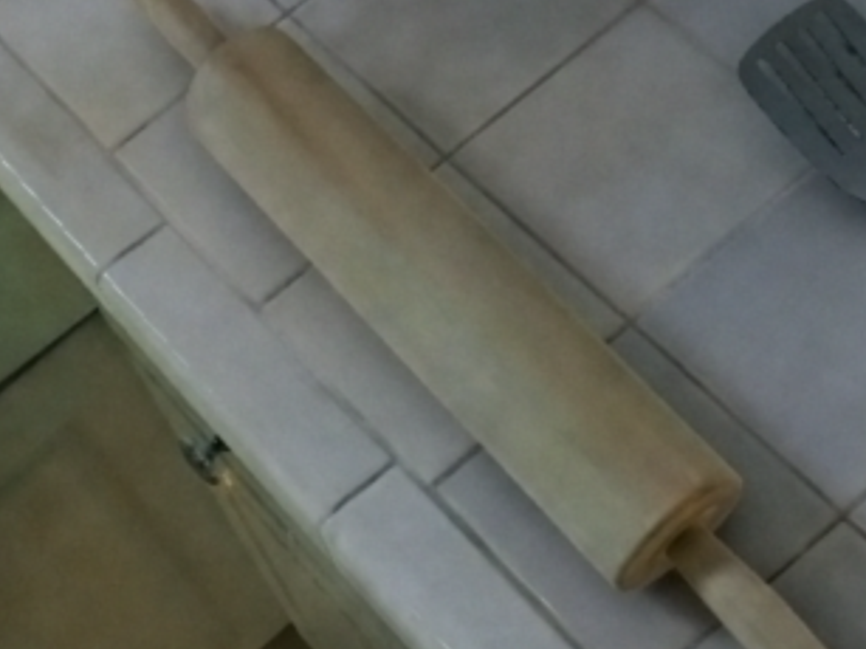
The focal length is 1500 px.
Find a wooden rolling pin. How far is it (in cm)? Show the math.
Position in the image: (263, 119)
Endpoints: (435, 394), (545, 285)
Span in the image = sqrt((545 - 435)**2 + (394 - 285)**2) = 155 px
Real span ~ 5.7 cm
Depth = focal length * real span / span in the image = 1500 * 5.7 / 155 = 55.2 cm
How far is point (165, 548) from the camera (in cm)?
116.6
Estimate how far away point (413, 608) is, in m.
0.564
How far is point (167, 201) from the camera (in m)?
0.656
